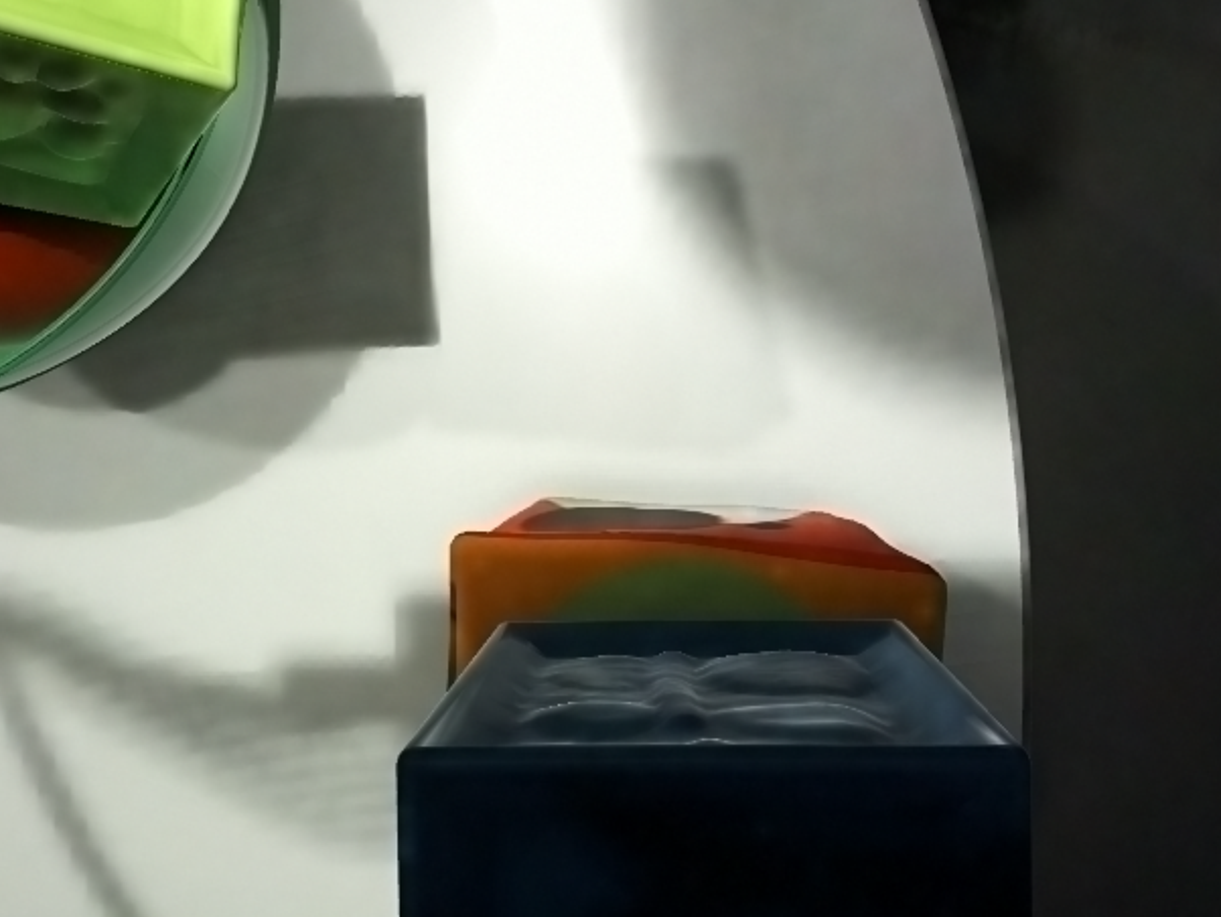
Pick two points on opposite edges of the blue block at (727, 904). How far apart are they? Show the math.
Real size ≈ 5.4 cm
Opposite edges: (400, 904), (1032, 904)
Apparent size = 1032 - 400 = 632 px
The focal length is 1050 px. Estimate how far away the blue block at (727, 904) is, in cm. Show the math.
Distance from the camera = focal length × real size / apparent size = 1050 × 5.4 / 632 = 9.0 cm
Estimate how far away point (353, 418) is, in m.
0.243
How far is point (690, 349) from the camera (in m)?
0.245
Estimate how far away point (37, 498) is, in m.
0.242
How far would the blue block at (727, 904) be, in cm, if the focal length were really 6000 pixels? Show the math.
Distance from the camera = focal length × real size / apparent size = 6000 × 5.4 / 632 = 51.3 cm
